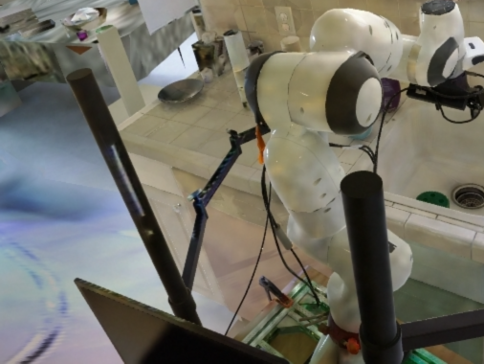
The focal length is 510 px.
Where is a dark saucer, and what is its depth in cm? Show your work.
Pixel: (171, 90)
Endpoints: (157, 98), (203, 83)
Apparent span = sqrt((203 - 157)**2 + (98 - 83)**2) = 48 px
Real span ~ 17.8 cm
Depth = focal length * real span / apparent span = 510 * 17.8 / 48 = 189.1 cm
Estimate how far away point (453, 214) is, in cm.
119.4
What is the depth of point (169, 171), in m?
1.705
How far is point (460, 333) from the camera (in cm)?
57.4
